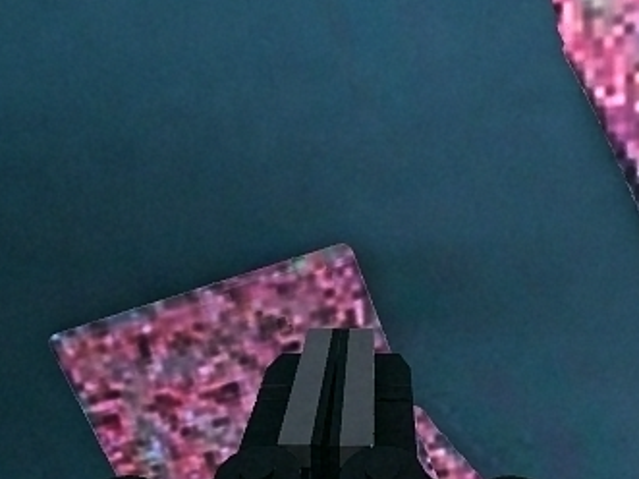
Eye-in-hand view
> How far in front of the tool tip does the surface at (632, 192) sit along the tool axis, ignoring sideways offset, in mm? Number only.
40
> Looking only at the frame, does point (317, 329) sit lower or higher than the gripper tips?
higher
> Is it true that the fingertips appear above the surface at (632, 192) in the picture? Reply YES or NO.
NO
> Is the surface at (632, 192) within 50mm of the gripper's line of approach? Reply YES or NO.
NO
